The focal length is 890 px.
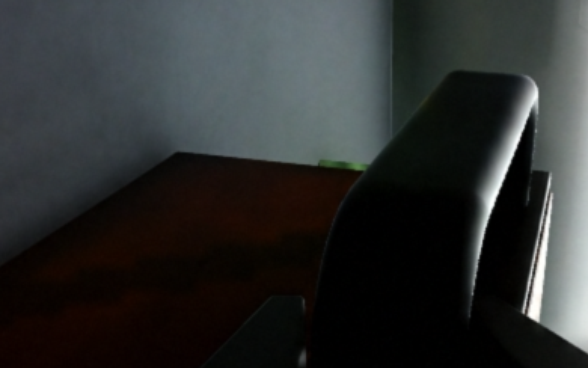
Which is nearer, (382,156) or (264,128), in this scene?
(382,156)

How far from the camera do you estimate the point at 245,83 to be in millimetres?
283

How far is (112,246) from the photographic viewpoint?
0.175 meters

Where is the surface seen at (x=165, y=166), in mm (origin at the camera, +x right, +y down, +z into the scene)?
(-32, -4, 223)

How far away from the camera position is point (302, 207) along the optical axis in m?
0.196

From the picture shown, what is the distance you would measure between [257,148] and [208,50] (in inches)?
2.14

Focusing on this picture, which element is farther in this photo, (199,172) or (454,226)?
(199,172)

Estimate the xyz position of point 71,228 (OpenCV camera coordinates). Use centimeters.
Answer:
(-4.6, 0.9, 18.4)

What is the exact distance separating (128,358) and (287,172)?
0.091 meters

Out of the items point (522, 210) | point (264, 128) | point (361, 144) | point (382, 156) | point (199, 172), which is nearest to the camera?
point (382, 156)

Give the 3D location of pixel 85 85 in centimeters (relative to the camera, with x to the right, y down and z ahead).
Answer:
(-4.5, -2.1, 19.3)

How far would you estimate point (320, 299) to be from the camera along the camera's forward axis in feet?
0.336

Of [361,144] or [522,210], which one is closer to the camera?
[522,210]

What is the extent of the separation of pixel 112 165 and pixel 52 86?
0.032 meters

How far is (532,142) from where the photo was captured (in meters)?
0.183

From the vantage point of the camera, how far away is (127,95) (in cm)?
21.1

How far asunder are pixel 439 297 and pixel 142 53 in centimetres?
13.7

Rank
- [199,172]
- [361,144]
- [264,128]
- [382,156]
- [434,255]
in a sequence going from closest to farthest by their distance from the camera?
[434,255] < [382,156] < [199,172] < [264,128] < [361,144]

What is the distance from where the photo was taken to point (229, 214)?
0.191 metres

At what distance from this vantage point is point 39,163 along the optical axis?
180 mm

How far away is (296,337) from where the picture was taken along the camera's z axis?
93 millimetres

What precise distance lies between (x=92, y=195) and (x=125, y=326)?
0.063 metres

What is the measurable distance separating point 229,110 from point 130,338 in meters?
0.141
